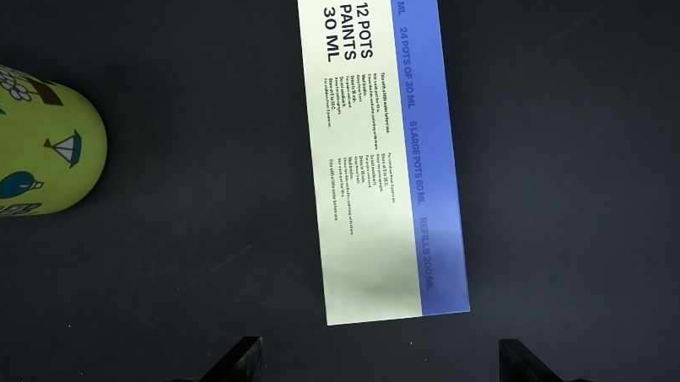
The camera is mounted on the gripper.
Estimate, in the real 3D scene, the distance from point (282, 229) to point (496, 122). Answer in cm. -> about 15.0 centimetres
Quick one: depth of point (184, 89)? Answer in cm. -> about 23.4 centimetres
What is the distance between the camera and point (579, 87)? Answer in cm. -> about 20.2 centimetres
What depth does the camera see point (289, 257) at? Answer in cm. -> about 22.6 centimetres
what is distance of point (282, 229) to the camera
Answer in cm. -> about 22.7 centimetres
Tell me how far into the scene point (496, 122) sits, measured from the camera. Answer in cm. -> about 20.9 centimetres
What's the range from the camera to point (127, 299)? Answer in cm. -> about 23.9 centimetres
